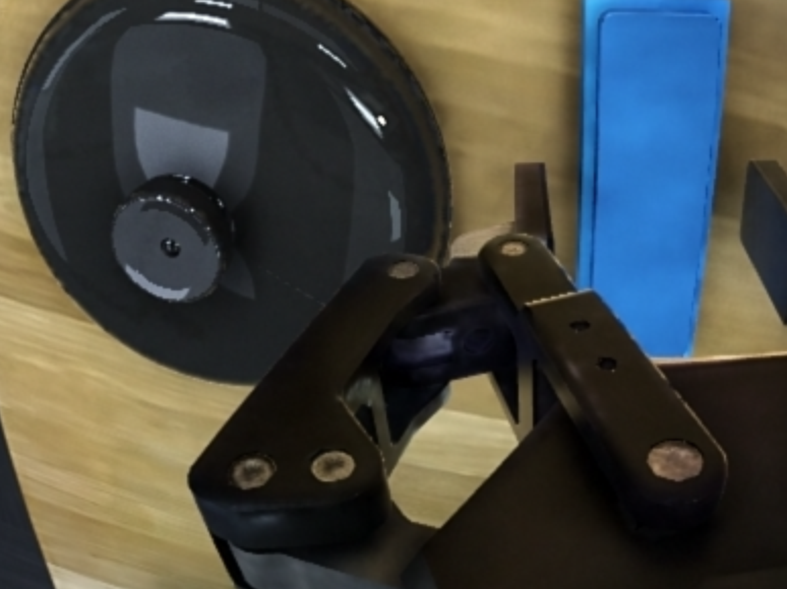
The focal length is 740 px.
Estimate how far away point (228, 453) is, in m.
0.083
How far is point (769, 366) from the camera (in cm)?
9.7
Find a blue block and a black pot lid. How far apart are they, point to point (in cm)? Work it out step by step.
Blue block: at (629, 246), depth ≈ 17.2 cm
Black pot lid: at (234, 177), depth ≈ 16.3 cm
Difference in the image plane ≈ 9.3 cm
Depth difference = 17.2 - 16.3 = 0.9 cm
Distance = √(difference in the image plane² + depth difference²) = √(9.3² + 0.9²) = 9.3 cm
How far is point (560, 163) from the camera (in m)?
0.178
